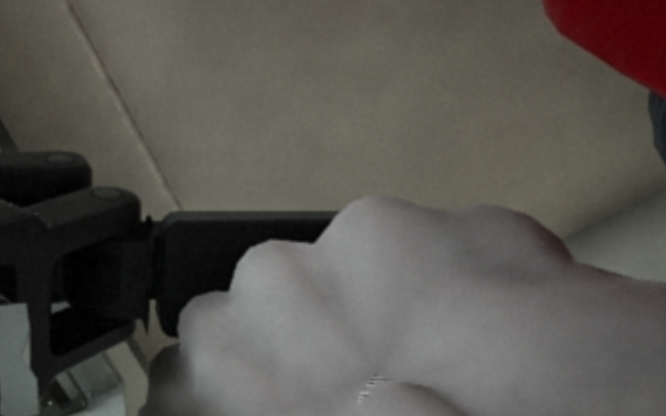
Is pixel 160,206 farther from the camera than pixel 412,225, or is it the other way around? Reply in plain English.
Pixel 160,206 is the farther one.

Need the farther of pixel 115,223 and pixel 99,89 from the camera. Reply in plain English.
Pixel 99,89, I'd say.

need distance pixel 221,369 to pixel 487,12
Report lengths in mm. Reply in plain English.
roughly 146 mm

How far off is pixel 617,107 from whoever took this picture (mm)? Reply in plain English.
297 mm from the camera.

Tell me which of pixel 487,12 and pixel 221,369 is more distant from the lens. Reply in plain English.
The farther one is pixel 487,12.

